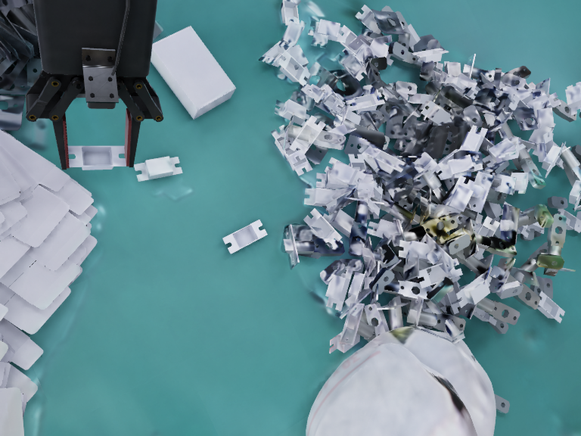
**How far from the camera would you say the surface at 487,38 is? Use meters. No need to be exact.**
0.98

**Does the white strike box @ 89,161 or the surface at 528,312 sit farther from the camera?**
surface at 528,312

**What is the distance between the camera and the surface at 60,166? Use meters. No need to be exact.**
0.64

